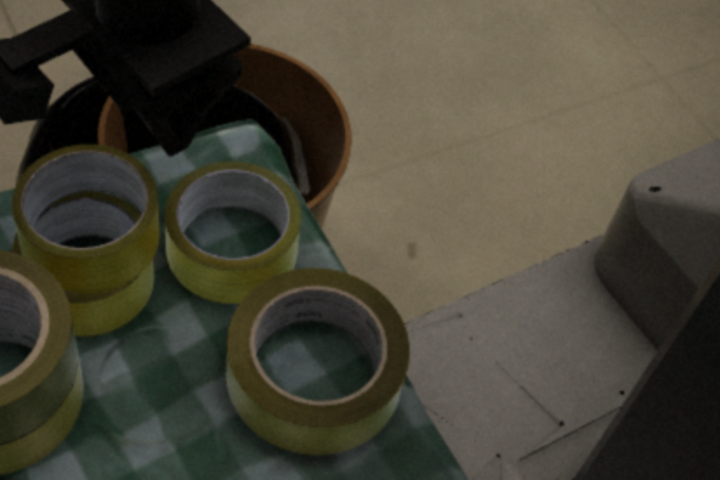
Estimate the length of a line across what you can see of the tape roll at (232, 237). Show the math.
True span ≈ 10.1 cm
Edges: (232, 161), (232, 303)
Span in the image = 303 - 161 = 142 px
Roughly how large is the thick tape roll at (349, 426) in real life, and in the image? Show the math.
True span ≈ 12.0 cm
Edges: (318, 269), (318, 455)
Span in the image = 455 - 269 = 186 px
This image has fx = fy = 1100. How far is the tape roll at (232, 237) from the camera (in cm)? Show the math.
Distance = focal length × true span / span in the image = 1100 × 10.1 / 142 = 78.2 cm
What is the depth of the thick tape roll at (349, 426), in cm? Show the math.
Distance = focal length × true span / span in the image = 1100 × 12.0 / 186 = 71.0 cm
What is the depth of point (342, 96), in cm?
147.0
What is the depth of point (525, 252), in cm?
133.2
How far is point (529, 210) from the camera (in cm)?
137.1
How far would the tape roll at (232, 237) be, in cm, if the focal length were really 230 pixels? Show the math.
Distance = focal length × true span / span in the image = 230 × 10.1 / 142 = 16.4 cm
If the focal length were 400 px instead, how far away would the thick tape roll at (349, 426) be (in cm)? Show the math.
Distance = focal length × true span / span in the image = 400 × 12.0 / 186 = 25.8 cm
